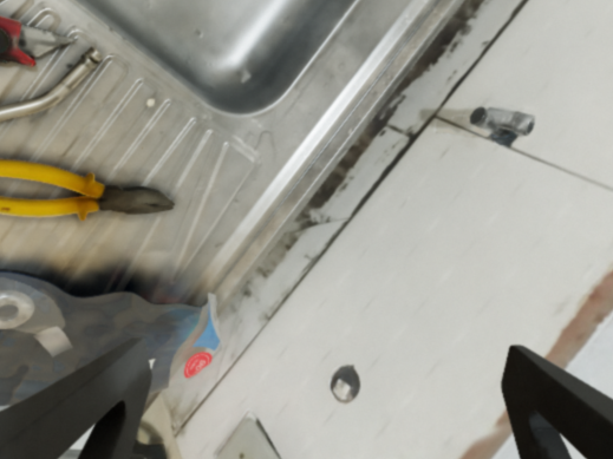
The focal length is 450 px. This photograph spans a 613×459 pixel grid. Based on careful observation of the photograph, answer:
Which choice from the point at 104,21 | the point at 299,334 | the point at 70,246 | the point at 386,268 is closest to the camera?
the point at 104,21

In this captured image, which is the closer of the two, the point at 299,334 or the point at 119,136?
the point at 119,136

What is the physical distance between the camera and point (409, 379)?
47.4cm

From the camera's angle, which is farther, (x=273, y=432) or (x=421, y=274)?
(x=273, y=432)

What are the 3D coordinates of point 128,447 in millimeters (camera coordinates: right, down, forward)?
(-41, 49, 105)

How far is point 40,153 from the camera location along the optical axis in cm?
43.5

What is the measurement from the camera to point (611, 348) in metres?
0.38

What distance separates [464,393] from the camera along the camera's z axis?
43.4 cm

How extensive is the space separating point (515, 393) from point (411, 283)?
0.42m

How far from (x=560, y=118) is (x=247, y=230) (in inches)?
15.71

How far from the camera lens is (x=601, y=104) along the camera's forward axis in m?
0.47

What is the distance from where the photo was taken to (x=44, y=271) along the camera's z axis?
1.620 feet

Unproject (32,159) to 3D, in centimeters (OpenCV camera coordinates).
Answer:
(-26.7, -6.9, 43.5)

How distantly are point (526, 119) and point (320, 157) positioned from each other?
0.25 metres

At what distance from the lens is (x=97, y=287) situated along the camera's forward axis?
535 mm

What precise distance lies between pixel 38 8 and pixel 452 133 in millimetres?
468

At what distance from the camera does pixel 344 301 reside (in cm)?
56.8
